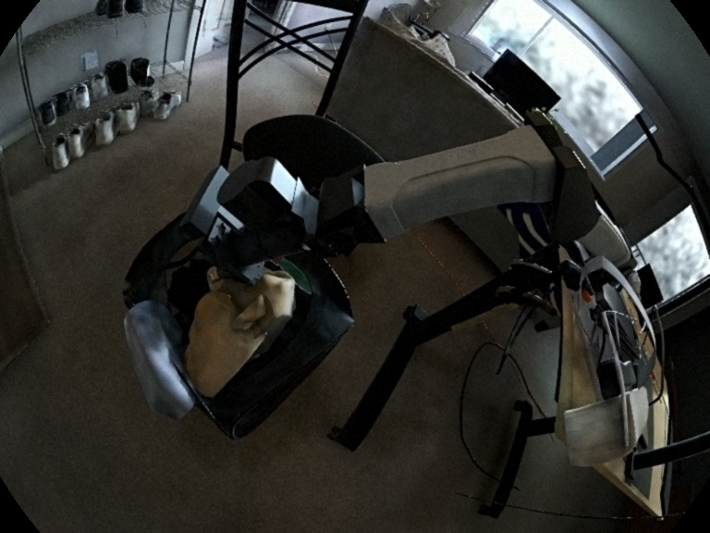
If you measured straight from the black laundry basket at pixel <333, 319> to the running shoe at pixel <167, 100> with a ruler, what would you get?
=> 152 cm
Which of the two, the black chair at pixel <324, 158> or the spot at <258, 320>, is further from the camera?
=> the black chair at pixel <324, 158>
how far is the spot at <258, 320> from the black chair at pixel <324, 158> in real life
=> 55 cm
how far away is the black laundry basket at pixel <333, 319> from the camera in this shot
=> 48 cm
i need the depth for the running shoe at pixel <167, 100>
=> 111 cm
